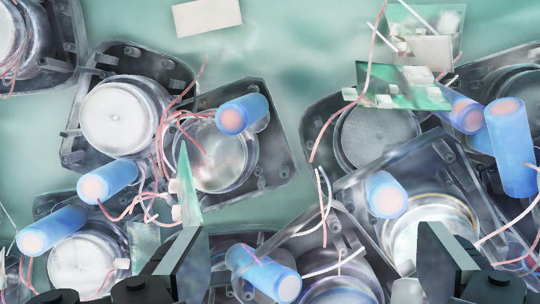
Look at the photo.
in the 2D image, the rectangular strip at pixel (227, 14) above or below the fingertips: above
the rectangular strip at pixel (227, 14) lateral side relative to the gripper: left
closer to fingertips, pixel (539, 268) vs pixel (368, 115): pixel (368, 115)
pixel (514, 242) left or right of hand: right
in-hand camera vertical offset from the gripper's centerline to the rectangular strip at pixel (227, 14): up by 9.5 centimeters
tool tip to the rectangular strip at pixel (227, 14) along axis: 20.8 centimeters
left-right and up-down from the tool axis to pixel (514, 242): right by 14.9 centimeters, down by 6.6 centimeters
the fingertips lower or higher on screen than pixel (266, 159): lower
